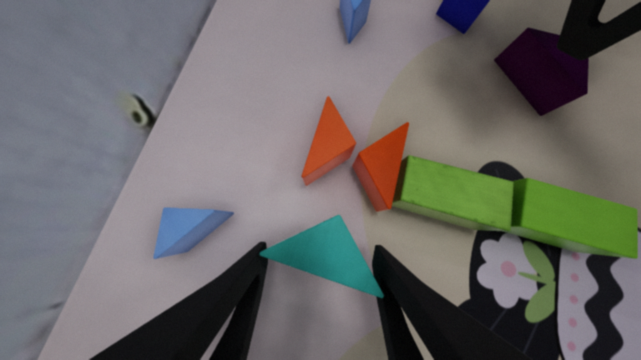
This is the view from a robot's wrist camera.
| camera depth of the light blue triangular block @ 197,223 (inches) | 4.4 |
| camera depth of the green rectangular block @ 491,201 (inches) | 4.5 |
| camera depth of the orange triangular block @ 378,179 (inches) | 4.6 |
| camera depth of the teal triangular block @ 325,251 (inches) | 3.5 |
